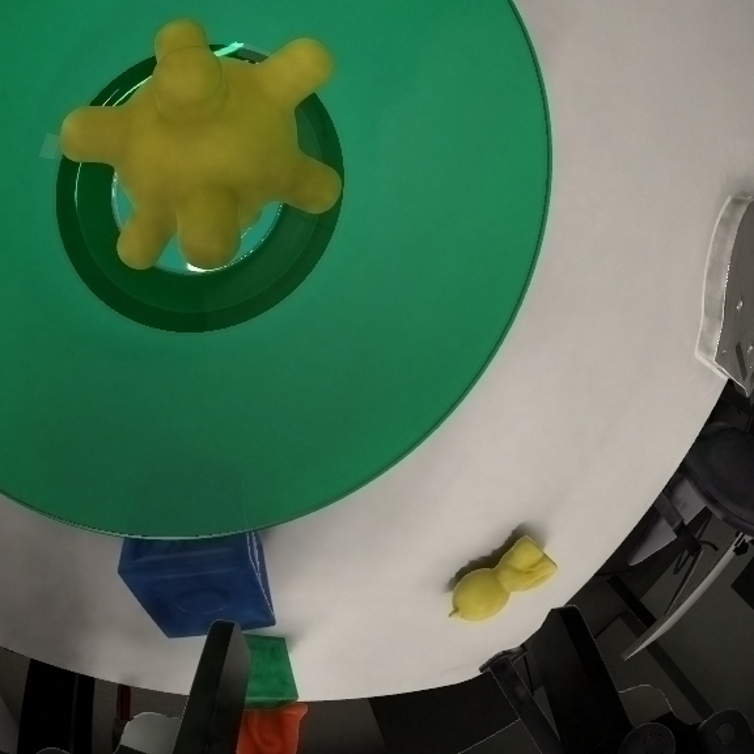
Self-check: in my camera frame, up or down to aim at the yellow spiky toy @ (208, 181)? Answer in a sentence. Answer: It's up.
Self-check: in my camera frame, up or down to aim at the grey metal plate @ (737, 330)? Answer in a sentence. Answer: It's up.
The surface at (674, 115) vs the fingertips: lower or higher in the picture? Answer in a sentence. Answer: The surface at (674, 115) is higher in the picture.
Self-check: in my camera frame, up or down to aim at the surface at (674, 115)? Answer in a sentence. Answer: It's up.
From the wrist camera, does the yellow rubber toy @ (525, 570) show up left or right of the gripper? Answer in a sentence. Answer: For the yellow rubber toy @ (525, 570), it's right.
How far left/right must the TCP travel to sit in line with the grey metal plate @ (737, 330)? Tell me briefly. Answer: 13.6 inches to the right, approximately.
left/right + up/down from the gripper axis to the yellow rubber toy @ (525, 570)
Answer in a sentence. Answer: It's 4.5 inches to the right and 5.2 inches down.
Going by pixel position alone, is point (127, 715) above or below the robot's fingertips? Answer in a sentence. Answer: In the shot, point (127, 715) is below the robot's fingertips.
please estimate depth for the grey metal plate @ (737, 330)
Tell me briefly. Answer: Approximately 9.5 inches.
